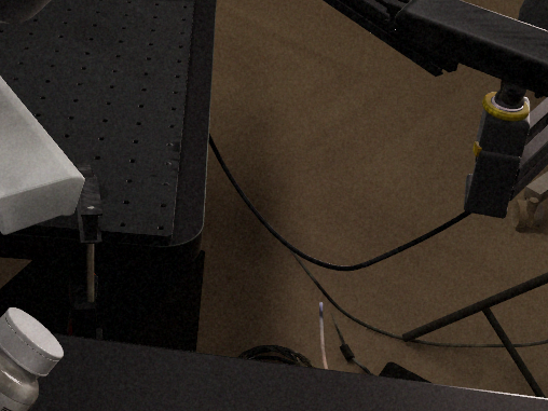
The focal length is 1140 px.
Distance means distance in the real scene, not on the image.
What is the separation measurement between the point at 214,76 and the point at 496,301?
40.17 inches

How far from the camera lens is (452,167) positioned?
2.357 m

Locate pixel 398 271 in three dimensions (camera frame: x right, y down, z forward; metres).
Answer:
(0.223, 0.118, 2.067)

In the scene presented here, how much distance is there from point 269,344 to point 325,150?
23.69 inches

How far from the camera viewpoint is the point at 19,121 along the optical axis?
0.524m

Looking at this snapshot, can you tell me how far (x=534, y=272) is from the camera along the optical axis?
210.6cm

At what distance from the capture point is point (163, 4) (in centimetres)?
121.1

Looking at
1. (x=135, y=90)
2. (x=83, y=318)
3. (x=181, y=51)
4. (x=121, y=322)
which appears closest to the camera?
(x=83, y=318)

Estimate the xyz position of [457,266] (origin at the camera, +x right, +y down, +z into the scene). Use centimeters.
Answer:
(33.4, 11.1, 209.5)

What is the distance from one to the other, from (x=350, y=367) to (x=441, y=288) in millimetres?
278

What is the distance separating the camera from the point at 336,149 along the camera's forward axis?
236.8cm

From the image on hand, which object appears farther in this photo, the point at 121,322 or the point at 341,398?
the point at 121,322

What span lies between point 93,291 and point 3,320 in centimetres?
29.5

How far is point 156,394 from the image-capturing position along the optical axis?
76.0cm

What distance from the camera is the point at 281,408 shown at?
762mm

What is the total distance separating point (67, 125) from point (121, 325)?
1.710 feet

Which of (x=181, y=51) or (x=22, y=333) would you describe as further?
(x=181, y=51)

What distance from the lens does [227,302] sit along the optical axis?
6.397 ft

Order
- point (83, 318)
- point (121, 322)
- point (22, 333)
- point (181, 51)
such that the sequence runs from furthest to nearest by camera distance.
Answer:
1. point (121, 322)
2. point (181, 51)
3. point (83, 318)
4. point (22, 333)

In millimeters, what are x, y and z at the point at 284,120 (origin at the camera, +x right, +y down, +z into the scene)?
(22, -182, 2439)

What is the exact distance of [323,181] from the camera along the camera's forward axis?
7.444ft

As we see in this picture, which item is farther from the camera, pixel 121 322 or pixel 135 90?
pixel 121 322

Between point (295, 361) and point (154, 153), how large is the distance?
903mm
